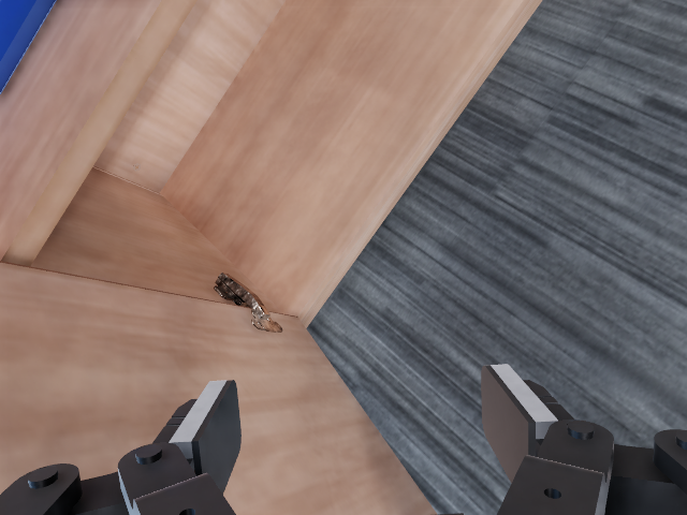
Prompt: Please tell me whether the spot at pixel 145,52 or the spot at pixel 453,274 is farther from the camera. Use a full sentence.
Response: Between the spot at pixel 145,52 and the spot at pixel 453,274, the more distant from the lens is the spot at pixel 453,274.

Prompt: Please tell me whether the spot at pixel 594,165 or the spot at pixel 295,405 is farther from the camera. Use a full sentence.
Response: Between the spot at pixel 594,165 and the spot at pixel 295,405, the more distant from the lens is the spot at pixel 594,165.

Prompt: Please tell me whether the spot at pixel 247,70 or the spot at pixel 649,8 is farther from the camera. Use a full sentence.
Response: Between the spot at pixel 247,70 and the spot at pixel 649,8, the more distant from the lens is the spot at pixel 247,70.

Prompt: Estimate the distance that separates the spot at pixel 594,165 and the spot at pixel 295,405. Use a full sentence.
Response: Measured in 3D, the distance from the spot at pixel 594,165 to the spot at pixel 295,405 is 49.1 centimetres.

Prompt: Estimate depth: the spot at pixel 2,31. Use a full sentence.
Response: The depth of the spot at pixel 2,31 is 41.9 centimetres.

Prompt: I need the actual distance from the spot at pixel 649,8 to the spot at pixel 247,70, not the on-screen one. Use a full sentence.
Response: From the spot at pixel 649,8 to the spot at pixel 247,70 it is 63.1 centimetres.

